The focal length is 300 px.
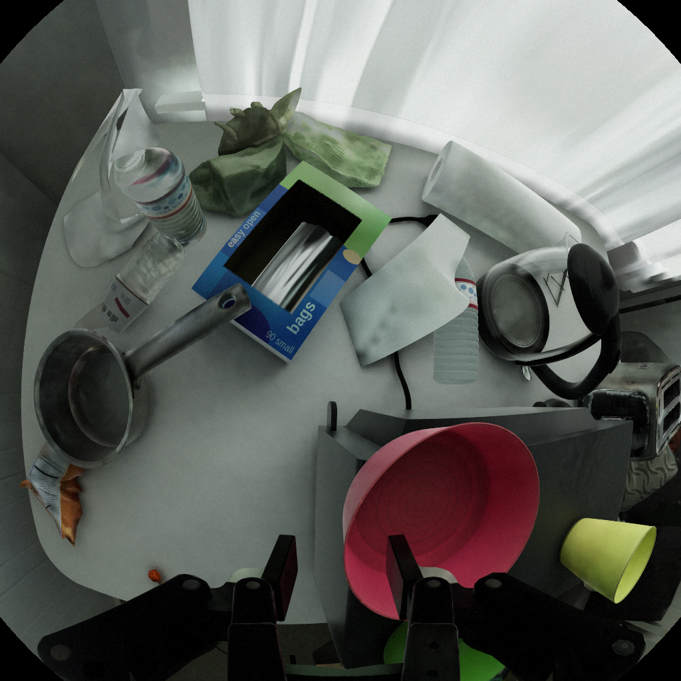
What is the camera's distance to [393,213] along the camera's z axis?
0.421 metres

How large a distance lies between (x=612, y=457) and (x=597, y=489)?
40 mm

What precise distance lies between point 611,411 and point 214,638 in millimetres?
607

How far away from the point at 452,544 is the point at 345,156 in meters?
0.477

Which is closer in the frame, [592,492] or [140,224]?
[592,492]

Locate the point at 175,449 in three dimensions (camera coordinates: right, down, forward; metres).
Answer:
(-0.206, 0.137, 0.323)

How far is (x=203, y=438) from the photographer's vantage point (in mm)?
332

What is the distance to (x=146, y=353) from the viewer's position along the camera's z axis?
25.4 cm

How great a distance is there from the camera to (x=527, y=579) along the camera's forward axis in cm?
18.0

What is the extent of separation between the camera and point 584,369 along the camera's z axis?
1.567 ft

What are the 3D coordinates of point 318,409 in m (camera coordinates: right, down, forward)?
(-0.027, 0.085, 0.366)

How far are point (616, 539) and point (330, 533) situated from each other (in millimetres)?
258

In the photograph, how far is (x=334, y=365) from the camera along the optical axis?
37.6 centimetres

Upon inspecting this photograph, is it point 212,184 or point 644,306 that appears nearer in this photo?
point 212,184

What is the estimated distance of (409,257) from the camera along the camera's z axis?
36.5 cm

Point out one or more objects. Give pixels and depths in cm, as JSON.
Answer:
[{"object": "metal pot", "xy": [84, 393], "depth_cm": 29.9}, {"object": "kettle", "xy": [555, 296], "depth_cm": 27.7}, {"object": "plastic bottle", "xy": [463, 338], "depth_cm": 35.2}, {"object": "white paper", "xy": [404, 292], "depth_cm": 36.8}, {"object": "zip bag box", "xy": [291, 228], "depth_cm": 38.4}, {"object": "paper towel roll", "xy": [521, 211], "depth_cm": 35.8}]

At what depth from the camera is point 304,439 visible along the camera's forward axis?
35.8 cm

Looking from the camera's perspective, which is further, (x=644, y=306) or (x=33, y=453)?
(x=644, y=306)
